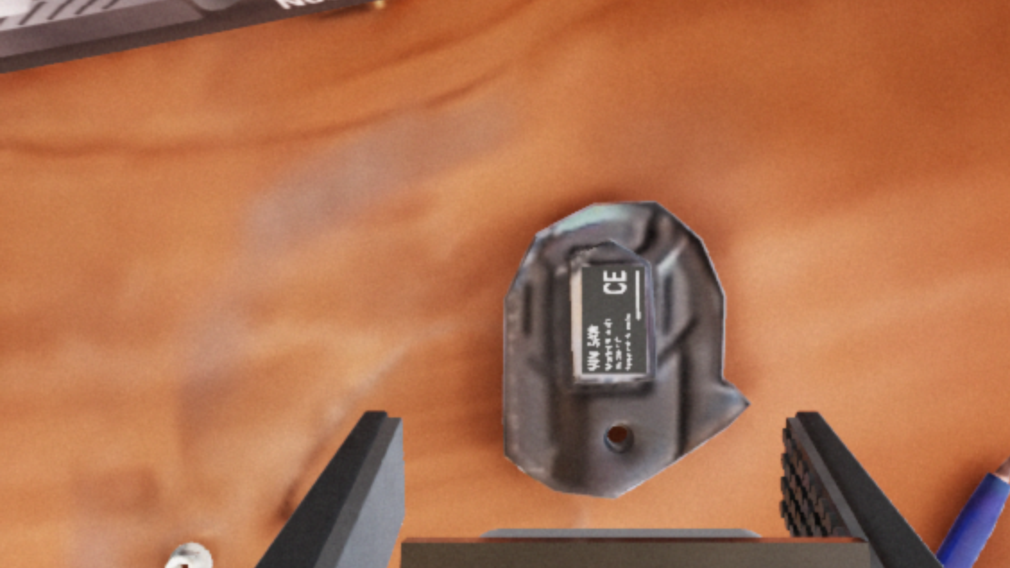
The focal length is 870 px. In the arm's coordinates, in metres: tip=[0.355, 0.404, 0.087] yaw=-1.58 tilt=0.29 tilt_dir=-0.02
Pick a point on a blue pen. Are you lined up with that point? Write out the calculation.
Blue pen: at (973, 533)
Where the gripper would land: (584, 395)
Gap right in the image: about 0.110 m
Gap up in the image: about -0.039 m
Image right, in the arm's axes = (cos(yaw), sin(yaw)) = (cos(-1.58), sin(-1.58)) = (-0.009, -1.000)
Image up, in the arm's axes = (-sin(yaw), cos(yaw)) = (1.000, -0.009)
Move = gap right * image right + gap up * image up = 0.110 * (-0.009, -1.000) + (-0.039) * (1.000, -0.009) = (-0.040, -0.110) m
New position = tip + move = (0.355, 0.404) + (-0.040, -0.110) = (0.315, 0.294) m
Length of the move = sqrt((-0.040)^2 + (-0.110)^2) = 0.117 m
Lined up (within 0.02 m)? 0.117 >= 0.02, so no
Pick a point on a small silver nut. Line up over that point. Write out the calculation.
Small silver nut: at (190, 550)
Where the gripper would land: (584, 395)
Gap right in the image: about -0.114 m
Gap up in the image: about -0.046 m
Image right, in the arm's axes = (cos(yaw), sin(yaw)) = (cos(-1.58), sin(-1.58)) = (-0.009, -1.000)
Image up, in the arm's axes = (-sin(yaw), cos(yaw)) = (1.000, -0.009)
Move = gap right * image right + gap up * image up = -0.114 * (-0.009, -1.000) + (-0.046) * (1.000, -0.009) = (-0.045, 0.114) m
New position = tip + move = (0.355, 0.404) + (-0.045, 0.114) = (0.310, 0.518) m
Length of the move = sqrt((-0.045)^2 + 0.114^2) = 0.123 m
Lined up to begin with (within 0.02 m)? 0.123 >= 0.02, so no
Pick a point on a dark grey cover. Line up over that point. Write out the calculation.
Dark grey cover: at (579, 321)
Where the gripper would land: (584, 395)
Gap right in the image: about -0.001 m
Gap up in the image: about 0.020 m
Image right, in the arm's axes = (cos(yaw), sin(yaw)) = (cos(-1.58), sin(-1.58)) = (-0.009, -1.000)
Image up, in the arm's axes = (-sin(yaw), cos(yaw)) = (1.000, -0.009)
Move = gap right * image right + gap up * image up = -0.001 * (-0.009, -1.000) + 0.020 * (1.000, -0.009) = (0.020, 0.001) m
New position = tip + move = (0.355, 0.404) + (0.020, 0.001) = (0.375, 0.405) m
Length of the move = sqrt(0.020^2 + 0.001^2) = 0.02002 m
Lined up to begin with (within 0.02 m)? 0.02002 >= 0.02, so no
